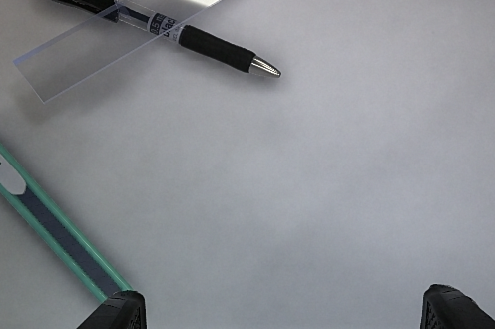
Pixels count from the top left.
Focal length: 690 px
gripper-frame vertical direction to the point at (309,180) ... down
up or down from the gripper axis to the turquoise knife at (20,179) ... down
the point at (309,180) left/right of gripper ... right
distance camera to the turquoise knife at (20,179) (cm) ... 32
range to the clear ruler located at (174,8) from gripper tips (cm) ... 26
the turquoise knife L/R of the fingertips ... left
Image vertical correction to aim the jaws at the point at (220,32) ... up
